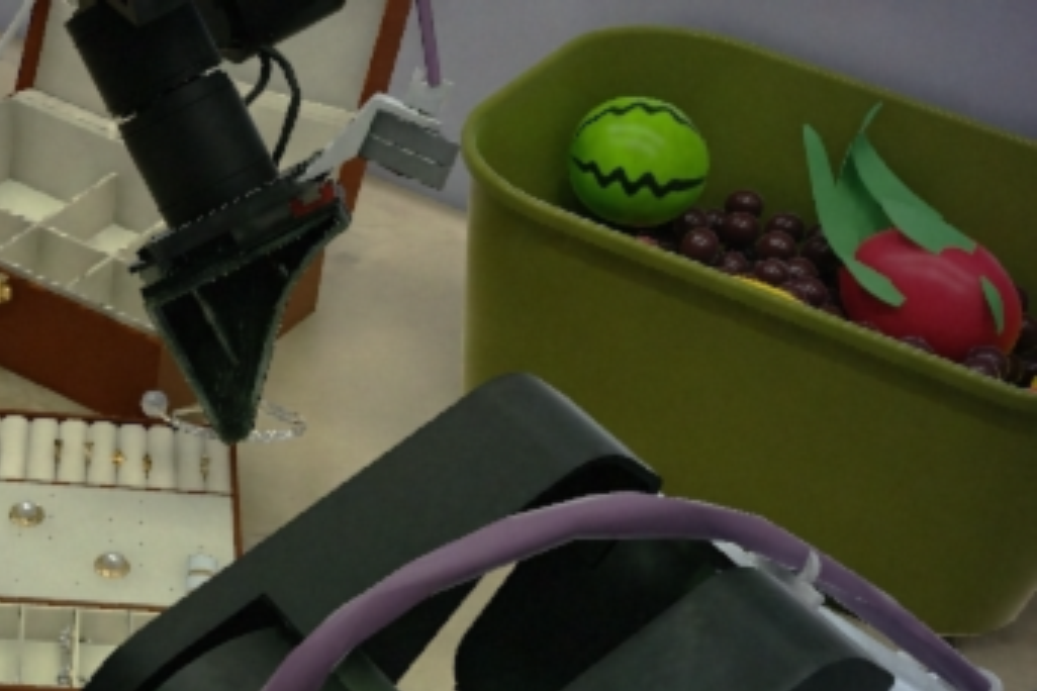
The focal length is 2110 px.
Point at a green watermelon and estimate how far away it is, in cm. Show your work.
Position in the image: (668, 162)
Opposite edges: (588, 113), (684, 210)
Size in the image = √((684 - 588)² + (210 - 113)²) = 136 px
True size ≈ 7.6 cm
Distance from the camera = focal length × true size / size in the image = 2110 × 7.6 / 136 = 117.9 cm
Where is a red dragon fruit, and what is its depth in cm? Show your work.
Position in the image: (929, 262)
Opposite edges: (803, 128), (968, 351)
Size in the image = √((968 - 803)² + (351 - 128)²) = 277 px
True size ≈ 15.2 cm
Distance from the camera = focal length × true size / size in the image = 2110 × 15.2 / 277 = 115.8 cm
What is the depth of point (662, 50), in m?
1.213
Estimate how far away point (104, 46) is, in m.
0.932
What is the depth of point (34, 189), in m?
1.302
